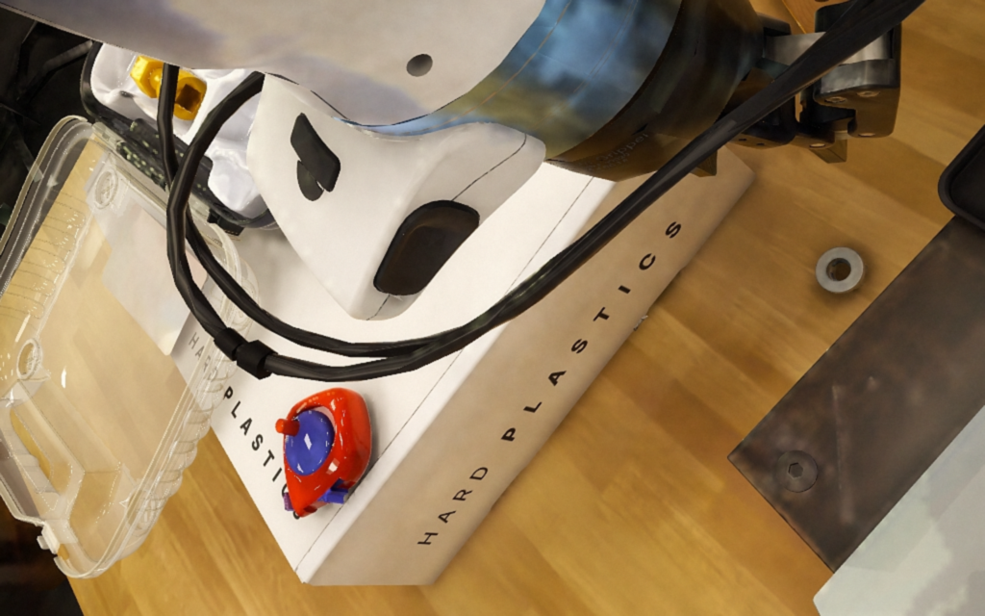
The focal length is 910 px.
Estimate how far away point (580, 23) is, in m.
0.18
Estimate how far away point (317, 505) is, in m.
0.49
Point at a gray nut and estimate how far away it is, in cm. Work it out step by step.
Location: (850, 283)
Opposite edges: (815, 269), (866, 269)
Apparent span = 866 − 815 = 51 px
Actual span ≈ 2.5 cm
Depth = focal length × actual span / apparent span = 910 × 2.5 / 51 = 44.6 cm
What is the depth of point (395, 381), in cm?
49.2
